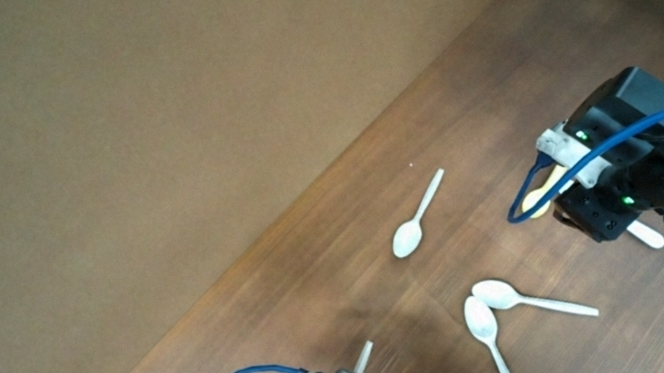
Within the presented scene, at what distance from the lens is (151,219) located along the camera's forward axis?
1.299ft

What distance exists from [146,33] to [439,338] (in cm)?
48.2

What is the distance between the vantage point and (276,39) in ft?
1.240

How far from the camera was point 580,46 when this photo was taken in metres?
0.641

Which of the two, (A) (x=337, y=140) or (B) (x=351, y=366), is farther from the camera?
(A) (x=337, y=140)

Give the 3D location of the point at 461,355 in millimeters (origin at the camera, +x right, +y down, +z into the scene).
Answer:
(179, 232, 472)

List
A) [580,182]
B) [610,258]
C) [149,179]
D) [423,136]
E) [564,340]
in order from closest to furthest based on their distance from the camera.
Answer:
[149,179] < [580,182] < [564,340] < [610,258] < [423,136]

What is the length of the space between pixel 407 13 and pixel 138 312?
0.552 m

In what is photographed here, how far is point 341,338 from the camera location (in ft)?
1.671

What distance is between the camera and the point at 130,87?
0.298 metres

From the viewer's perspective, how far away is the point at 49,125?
0.271m

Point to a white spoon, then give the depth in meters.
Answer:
(401,240), 0.548 meters

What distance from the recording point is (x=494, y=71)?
2.137 ft

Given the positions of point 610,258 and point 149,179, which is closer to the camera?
point 149,179

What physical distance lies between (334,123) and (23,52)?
377mm

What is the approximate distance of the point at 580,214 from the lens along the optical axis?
377 mm

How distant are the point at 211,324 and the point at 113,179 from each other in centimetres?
30.9

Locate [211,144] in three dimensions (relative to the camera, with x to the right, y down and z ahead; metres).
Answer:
(-0.129, -0.045, 0.397)
